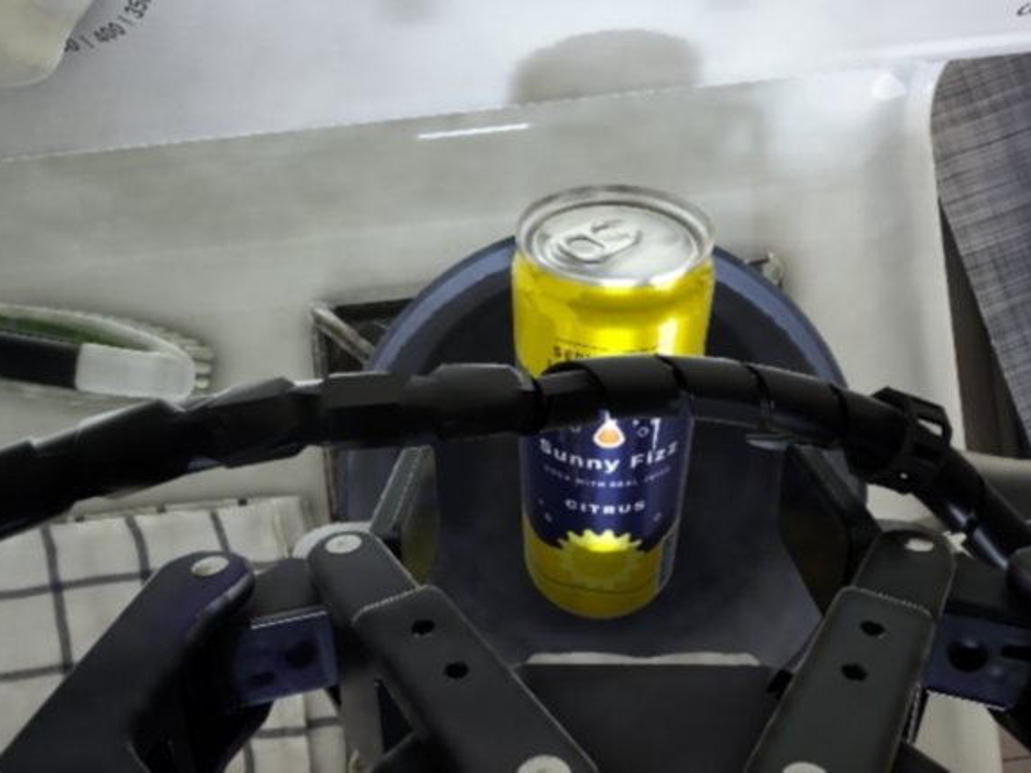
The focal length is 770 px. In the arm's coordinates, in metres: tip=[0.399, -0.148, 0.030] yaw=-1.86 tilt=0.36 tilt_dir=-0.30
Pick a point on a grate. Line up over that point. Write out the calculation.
Grate: pixel (339, 331)
Going straight down, the gripper lands at: (596, 452)
Gap right in the image: about -0.102 m
Gap up in the image: about 0.043 m
Image right, in the arm's axes = (cos(yaw), sin(yaw)) = (cos(-1.86), sin(-1.86)) = (-0.285, -0.958)
Image up, in the arm's axes = (-sin(yaw), cos(yaw)) = (0.958, -0.285)
Move = gap right * image right + gap up * image up = -0.102 * (-0.285, -0.958) + 0.043 * (0.958, -0.285) = (0.070, 0.085) m
Target = tip + move = (0.399, -0.148) + (0.070, 0.085) = (0.469, -0.063) m
Distance to move = sqrt(0.070^2 + 0.085^2) = 0.110 m
Lined up before the move (within 0.02 m)? 0.110 >= 0.02, so no
